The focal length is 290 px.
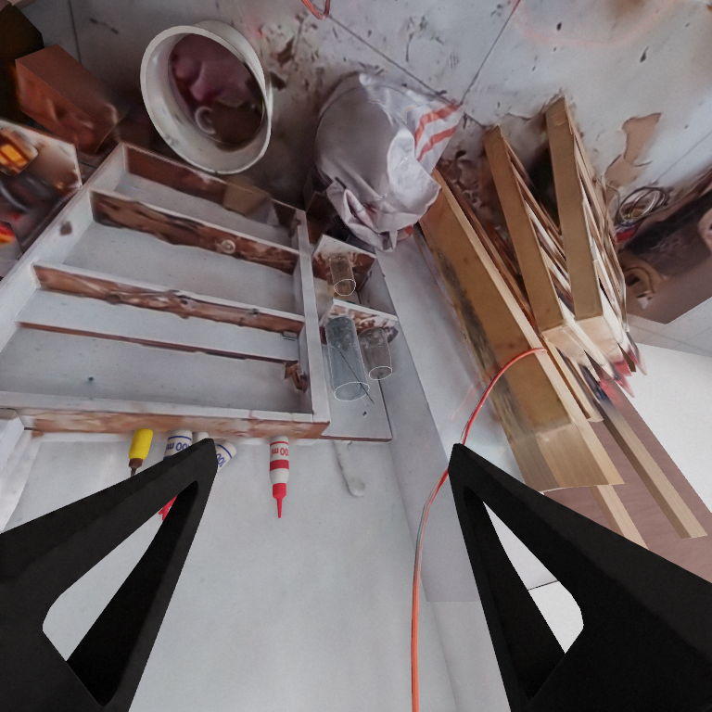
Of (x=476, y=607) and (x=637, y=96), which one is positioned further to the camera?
(x=637, y=96)

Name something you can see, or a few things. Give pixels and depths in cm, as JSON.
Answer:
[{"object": "clear glass container", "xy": [347, 340], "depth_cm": 70.7}, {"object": "white bucket", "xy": [203, 117], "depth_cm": 85.8}, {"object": "white sack", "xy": [379, 194], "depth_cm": 93.9}, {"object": "red cord", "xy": [413, 616], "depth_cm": 43.4}]

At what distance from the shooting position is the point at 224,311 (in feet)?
2.285

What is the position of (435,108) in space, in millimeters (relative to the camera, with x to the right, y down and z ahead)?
(272, -847, 1011)

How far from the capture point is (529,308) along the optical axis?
949 millimetres

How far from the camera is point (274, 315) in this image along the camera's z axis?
2.400ft

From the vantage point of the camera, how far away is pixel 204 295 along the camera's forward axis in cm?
67.1

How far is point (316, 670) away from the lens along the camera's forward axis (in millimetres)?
464

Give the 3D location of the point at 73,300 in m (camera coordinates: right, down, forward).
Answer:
(-0.567, -0.111, 0.592)

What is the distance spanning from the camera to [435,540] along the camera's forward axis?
59.5 centimetres

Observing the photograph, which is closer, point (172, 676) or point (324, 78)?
point (172, 676)

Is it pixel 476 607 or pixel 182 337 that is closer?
pixel 476 607

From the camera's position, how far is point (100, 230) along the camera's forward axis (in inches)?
29.44

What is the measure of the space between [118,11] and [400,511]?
150.8cm

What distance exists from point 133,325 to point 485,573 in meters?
0.741

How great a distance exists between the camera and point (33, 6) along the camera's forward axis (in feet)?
2.541

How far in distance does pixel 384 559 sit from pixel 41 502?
0.590m

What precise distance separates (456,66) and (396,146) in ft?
1.485
